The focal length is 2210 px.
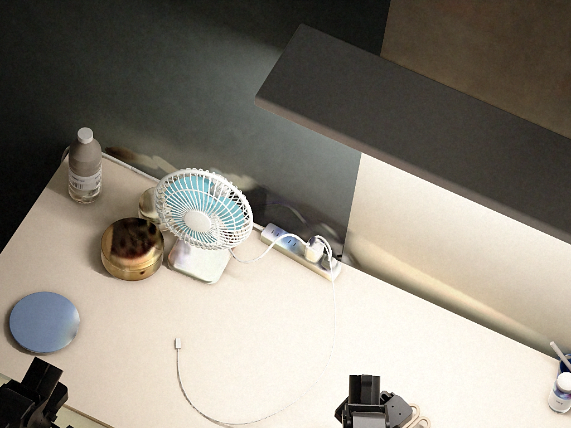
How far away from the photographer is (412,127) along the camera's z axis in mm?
3764

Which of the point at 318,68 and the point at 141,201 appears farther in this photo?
the point at 141,201

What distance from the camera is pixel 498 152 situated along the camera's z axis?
375.0 centimetres

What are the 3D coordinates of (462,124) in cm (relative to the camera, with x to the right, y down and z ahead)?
(30.3, -15.3, 377.6)

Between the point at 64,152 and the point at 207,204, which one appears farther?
the point at 64,152

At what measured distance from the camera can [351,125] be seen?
12.325ft

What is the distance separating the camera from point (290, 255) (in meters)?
4.393

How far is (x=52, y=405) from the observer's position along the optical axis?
394.6 centimetres

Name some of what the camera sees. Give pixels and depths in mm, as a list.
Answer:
- gold round tin (118, 273): 4331 mm
- white desk fan (206, 193): 4162 mm
- water bottle (90, 160): 4311 mm

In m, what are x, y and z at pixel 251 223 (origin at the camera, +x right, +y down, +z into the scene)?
(-0.064, 0.019, 4.212)

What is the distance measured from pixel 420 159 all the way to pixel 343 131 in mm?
139

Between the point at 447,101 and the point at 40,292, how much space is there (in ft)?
3.186

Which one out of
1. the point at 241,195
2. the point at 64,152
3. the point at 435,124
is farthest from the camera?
the point at 64,152

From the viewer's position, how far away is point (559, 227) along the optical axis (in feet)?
12.059

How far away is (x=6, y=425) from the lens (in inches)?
148.21

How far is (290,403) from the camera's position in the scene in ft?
13.739

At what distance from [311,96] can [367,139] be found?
0.127m

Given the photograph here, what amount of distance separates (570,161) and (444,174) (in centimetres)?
22.1
